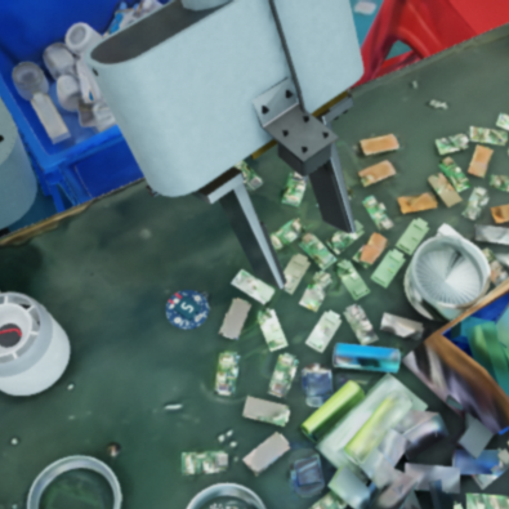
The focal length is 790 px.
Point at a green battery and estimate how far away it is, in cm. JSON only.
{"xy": [330, 418], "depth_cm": 55.6}
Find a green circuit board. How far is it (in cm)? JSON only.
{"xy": [411, 239], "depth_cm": 64.1}
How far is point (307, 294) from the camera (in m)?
0.609
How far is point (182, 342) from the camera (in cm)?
58.3
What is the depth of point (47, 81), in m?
1.519
